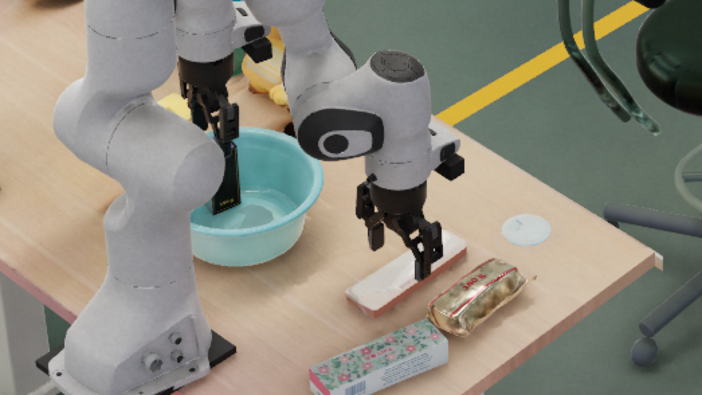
I'd like to know how much farther the spot at 682,302 is than the round disc at 529,231 from where the camera is.
=> 0.87 m.
What's the depth to the gold snack packet at 481,289?
=> 4.41 m.
camera to the spot at 333,371 distance pls
=> 4.30 m.
Less than 8 m between the lens and the spot at 157,384? Answer yes or no.
=> Yes.
If you measured straight from the round disc at 529,231 to the floral long box at 345,382 with a ruler, what would you get?
=> 0.42 m.
